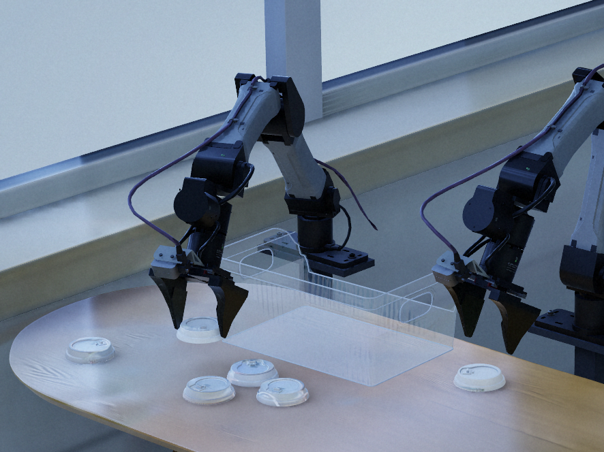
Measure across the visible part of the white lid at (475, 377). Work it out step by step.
Physical size ≈ 7.7 cm
Endpoints: (454, 377), (504, 377)
Size in the image = 504 - 454 = 50 px
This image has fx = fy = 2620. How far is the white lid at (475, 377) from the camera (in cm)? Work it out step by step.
Distance = focal length * physical size / size in the image = 2620 * 7.7 / 50 = 403.5 cm
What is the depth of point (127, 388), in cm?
408.4
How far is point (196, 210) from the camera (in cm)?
403.1
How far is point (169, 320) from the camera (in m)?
4.36
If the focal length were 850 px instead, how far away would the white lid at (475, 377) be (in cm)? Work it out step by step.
Distance = focal length * physical size / size in the image = 850 * 7.7 / 50 = 130.9 cm
